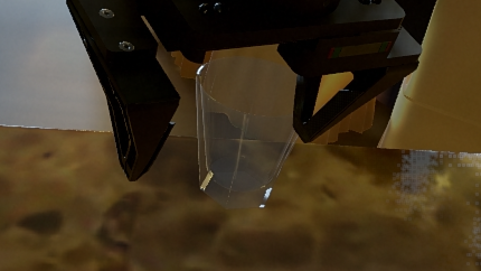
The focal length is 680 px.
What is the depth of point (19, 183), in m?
0.45
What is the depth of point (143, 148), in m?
0.28
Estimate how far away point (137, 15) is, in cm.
26.4
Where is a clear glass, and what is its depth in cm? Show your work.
Pixel: (233, 151)
Opposite edges: (246, 57), (248, 208)
Apparent size = √((248 - 246)² + (208 - 57)²) = 151 px
True size ≈ 10.5 cm
Distance = focal length × true size / apparent size = 680 × 10.5 / 151 = 47.3 cm
